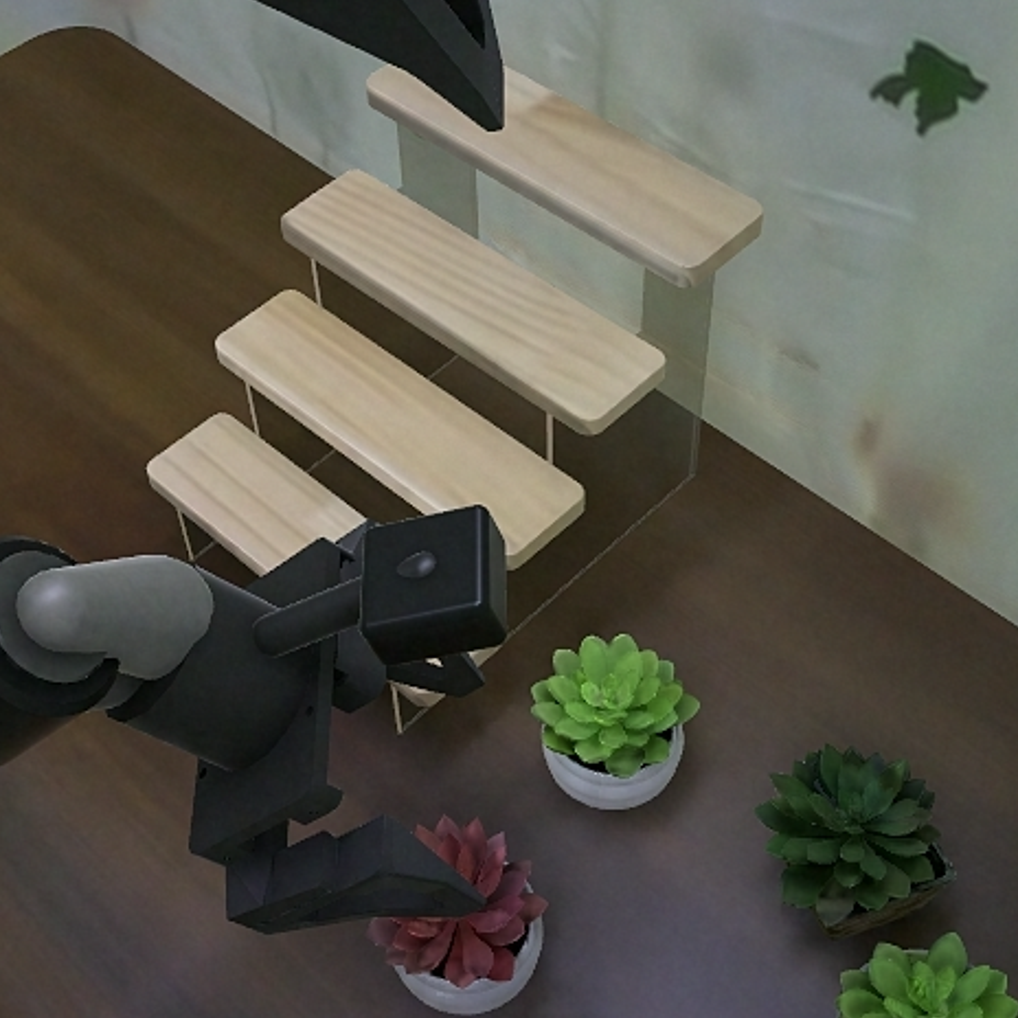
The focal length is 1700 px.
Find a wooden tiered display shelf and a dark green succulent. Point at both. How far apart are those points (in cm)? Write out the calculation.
Wooden tiered display shelf: pixel (369, 409), depth ≈ 78.8 cm
Dark green succulent: pixel (869, 815), depth ≈ 68.0 cm
Gap across the image ≈ 26.4 cm
Depth gap = 78.8 - 68.0 = 10.8 cm
Total distance = √(gap across the image² + depth gap²) = √(26.4² + 10.8²) = 28.5 cm
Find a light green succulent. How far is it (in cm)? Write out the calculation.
Location: (604, 755)
Edge pixels: (564, 791), (652, 652)
Size in the image = √((652 - 564)² + (791 - 652)²) = 165 px
Real size ≈ 7.4 cm
Depth = focal length · real size / size in the image = 1700 · 7.4 / 165 = 76.2 cm
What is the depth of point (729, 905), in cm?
72.9
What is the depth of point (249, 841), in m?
0.565
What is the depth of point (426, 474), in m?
0.760
